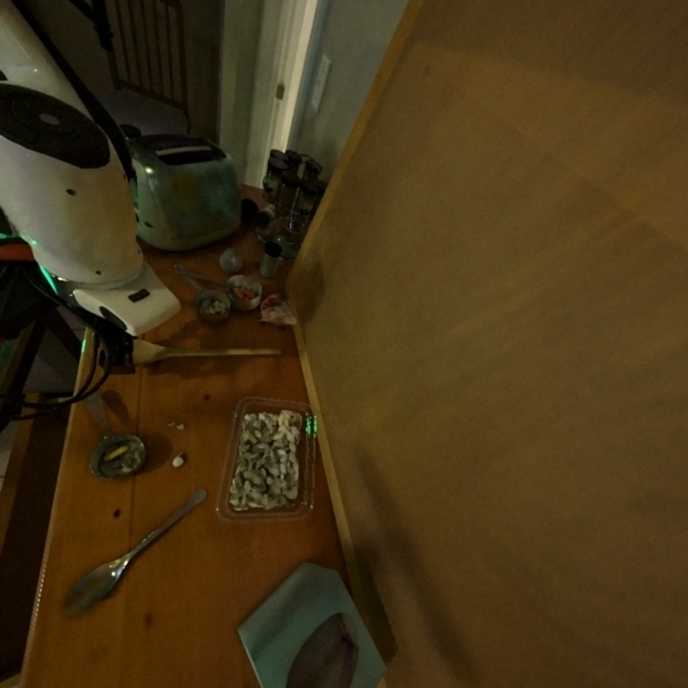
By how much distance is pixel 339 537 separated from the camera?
1.492 feet

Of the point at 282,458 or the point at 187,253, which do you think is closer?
the point at 282,458

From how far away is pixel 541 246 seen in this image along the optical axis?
0.687 feet

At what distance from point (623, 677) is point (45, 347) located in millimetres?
1119

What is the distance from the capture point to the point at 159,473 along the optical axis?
40.8 cm

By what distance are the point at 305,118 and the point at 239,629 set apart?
48.52 inches

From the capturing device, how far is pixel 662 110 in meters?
0.158

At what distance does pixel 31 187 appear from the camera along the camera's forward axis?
0.192m

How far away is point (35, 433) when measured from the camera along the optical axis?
0.450 m

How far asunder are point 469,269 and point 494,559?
0.894 ft

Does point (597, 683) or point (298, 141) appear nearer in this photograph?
point (597, 683)

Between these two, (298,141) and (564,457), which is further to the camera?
(298,141)

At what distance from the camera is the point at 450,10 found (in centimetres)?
28.7

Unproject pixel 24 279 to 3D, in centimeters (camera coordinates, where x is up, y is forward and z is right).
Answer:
(7.1, 28.1, -34.7)

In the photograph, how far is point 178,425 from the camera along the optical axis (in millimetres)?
452

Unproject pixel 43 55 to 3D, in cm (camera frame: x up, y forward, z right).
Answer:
(27.3, 24.4, -28.4)

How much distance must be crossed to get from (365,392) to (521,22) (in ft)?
1.365
